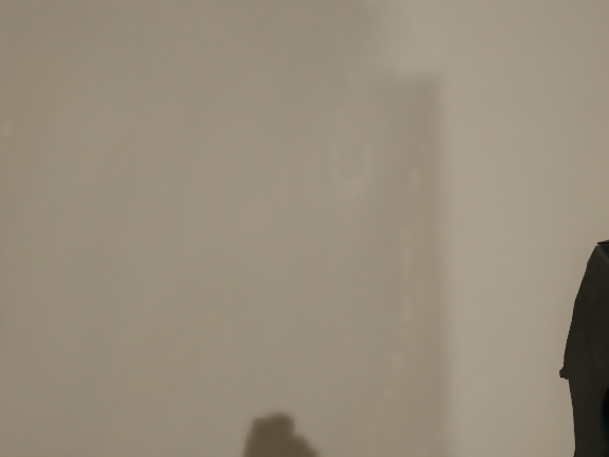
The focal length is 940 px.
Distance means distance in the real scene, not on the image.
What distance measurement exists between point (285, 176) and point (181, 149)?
1.6 cm

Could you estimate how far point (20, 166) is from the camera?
13.7 centimetres

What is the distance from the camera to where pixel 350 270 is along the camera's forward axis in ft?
0.460

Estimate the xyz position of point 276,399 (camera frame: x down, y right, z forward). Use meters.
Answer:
(0.026, -0.004, 0.146)

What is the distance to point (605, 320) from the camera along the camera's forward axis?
0.255 feet

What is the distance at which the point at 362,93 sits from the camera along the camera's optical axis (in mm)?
134

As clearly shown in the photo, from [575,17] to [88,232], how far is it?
7.7 cm

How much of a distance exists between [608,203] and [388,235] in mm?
34

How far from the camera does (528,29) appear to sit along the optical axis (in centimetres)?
13.3

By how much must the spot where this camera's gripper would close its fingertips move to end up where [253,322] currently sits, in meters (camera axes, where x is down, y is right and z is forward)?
(0.007, -0.005, 0.056)

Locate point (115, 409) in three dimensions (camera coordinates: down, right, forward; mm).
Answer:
(28, -29, 146)

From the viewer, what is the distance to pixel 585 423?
0.271 feet

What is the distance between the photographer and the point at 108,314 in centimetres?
14.2

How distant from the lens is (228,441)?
0.147 metres

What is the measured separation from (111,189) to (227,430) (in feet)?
0.137

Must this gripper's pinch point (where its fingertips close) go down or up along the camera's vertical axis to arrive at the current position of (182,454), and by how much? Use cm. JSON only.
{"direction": "down", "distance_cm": 2.9}

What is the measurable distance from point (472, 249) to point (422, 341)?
0.016 meters

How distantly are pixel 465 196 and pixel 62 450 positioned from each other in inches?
2.90

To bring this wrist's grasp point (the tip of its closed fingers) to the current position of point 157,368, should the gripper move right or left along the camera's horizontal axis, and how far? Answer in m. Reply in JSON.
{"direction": "left", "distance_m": 0.019}

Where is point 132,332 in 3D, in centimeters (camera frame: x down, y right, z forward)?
(1.6, -2.6, 14.3)

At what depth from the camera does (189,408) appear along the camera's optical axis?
5.76 inches

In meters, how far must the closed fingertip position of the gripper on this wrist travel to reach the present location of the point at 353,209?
0.053
